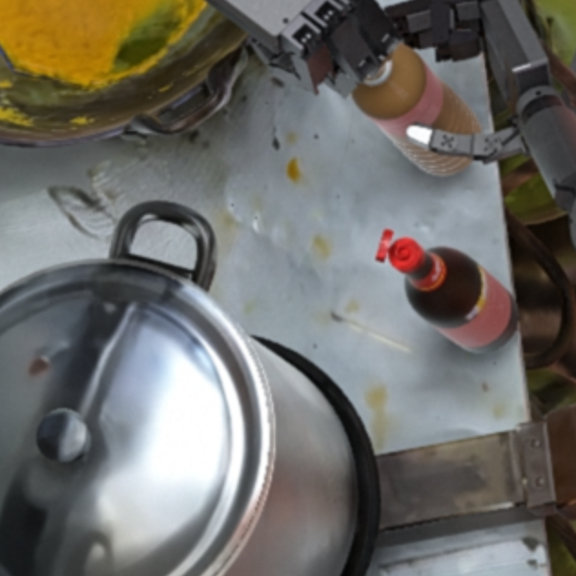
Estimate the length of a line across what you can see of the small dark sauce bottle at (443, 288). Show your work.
Actual span: about 7.0 cm
Edges: (421, 317), (469, 257)
Span in pixels = sqrt((469 - 421)^2 + (317 - 257)^2) = 77 px
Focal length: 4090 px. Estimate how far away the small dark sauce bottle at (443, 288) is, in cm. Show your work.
Depth = focal length * actual span / span in pixels = 4090 * 7.0 / 77 = 371.8 cm
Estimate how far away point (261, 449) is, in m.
3.487
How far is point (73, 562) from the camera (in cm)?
349.6
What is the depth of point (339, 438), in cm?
373.3
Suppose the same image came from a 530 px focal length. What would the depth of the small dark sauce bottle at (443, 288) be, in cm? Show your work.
Depth = focal length * actual span / span in pixels = 530 * 7.0 / 77 = 48.2 cm
